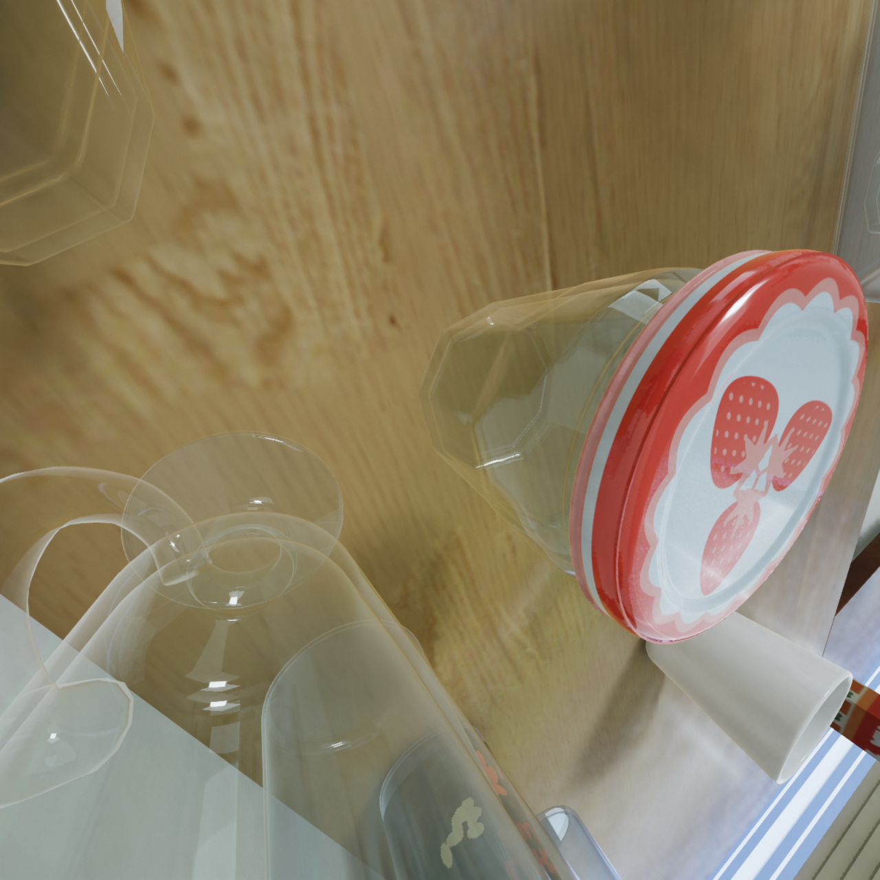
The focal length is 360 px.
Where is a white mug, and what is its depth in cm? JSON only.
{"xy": [793, 690], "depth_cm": 20.9}
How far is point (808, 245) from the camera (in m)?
0.227
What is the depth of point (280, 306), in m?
0.108
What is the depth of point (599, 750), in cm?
31.1
